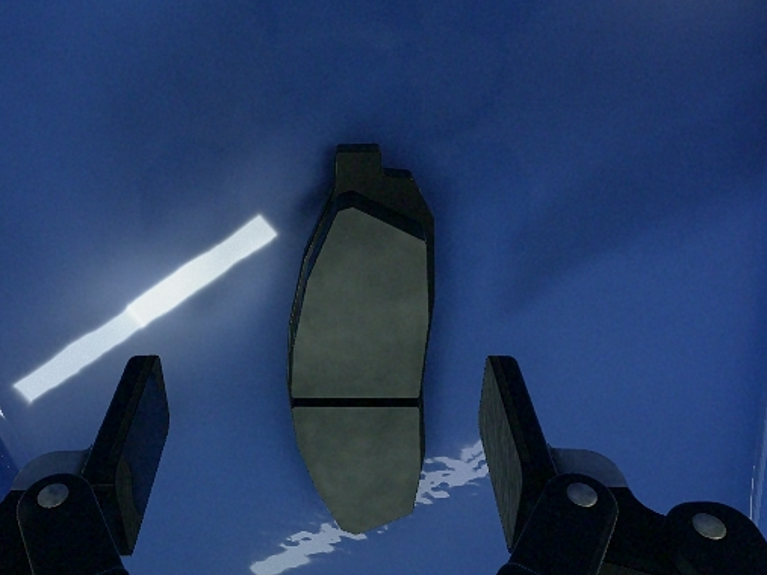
The forward distance from the fingertips along the gripper's axis to the spot at (301, 250) is 2 centimeters.
According to the wrist camera, the spot at (764, 118) sits relative to the claw's center line at 5 centimeters up.
Relative to where the jaws point in the wrist view, the spot at (301, 250) is 2 centimeters up.
Relative to the jaws, the side-to-side position of the spot at (764, 118) is 10 centimeters right.
